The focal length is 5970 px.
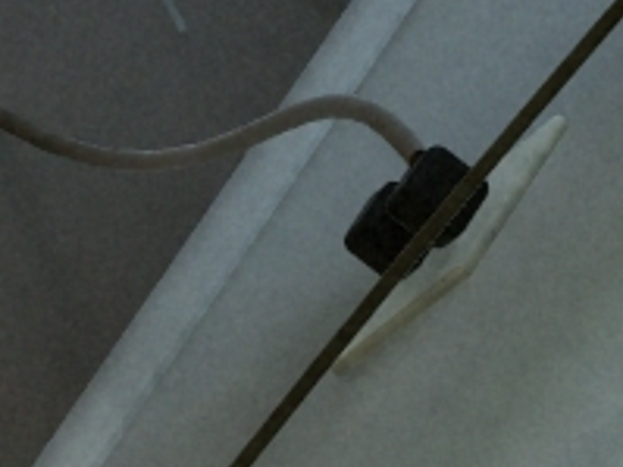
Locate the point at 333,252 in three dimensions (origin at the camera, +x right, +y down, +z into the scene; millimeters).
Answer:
(8, 7, 2297)

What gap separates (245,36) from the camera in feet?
8.765

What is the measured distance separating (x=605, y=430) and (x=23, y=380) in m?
0.999

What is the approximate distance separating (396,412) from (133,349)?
2.040 feet

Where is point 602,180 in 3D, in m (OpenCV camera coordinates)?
(0.091, -0.017, 1.872)

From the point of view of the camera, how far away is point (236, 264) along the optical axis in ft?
8.296

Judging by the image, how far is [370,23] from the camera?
2.608 meters

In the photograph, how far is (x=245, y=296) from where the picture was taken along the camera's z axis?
2.437 meters

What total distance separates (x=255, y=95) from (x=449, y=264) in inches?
27.05

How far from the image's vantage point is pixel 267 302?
7.762ft

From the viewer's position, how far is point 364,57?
2584 millimetres

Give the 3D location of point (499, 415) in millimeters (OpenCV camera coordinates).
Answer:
(55, 53, 1756)

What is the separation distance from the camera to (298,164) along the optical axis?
8.381 feet

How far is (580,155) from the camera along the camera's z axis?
6.366 feet

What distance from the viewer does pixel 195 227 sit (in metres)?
2.633
